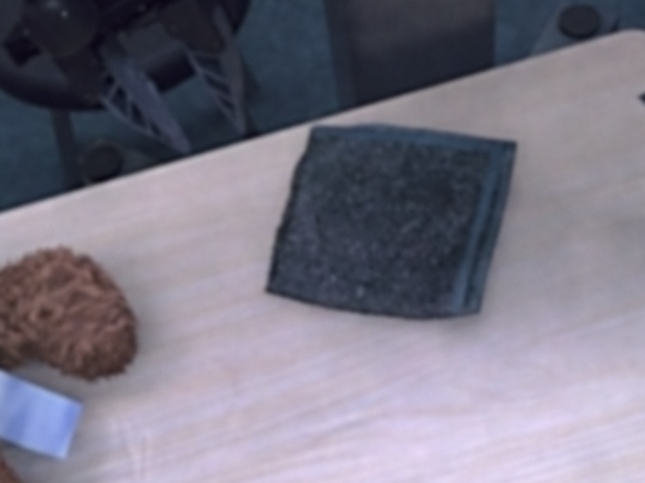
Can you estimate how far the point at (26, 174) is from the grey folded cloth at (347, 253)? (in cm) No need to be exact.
100
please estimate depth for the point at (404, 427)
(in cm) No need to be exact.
65
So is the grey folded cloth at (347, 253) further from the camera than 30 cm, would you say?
Yes.
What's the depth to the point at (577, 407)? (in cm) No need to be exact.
64
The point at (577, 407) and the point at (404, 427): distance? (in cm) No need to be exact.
11
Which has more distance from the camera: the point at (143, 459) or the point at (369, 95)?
point at (369, 95)
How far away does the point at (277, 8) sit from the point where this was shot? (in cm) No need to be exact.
172
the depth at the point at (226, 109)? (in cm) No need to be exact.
57
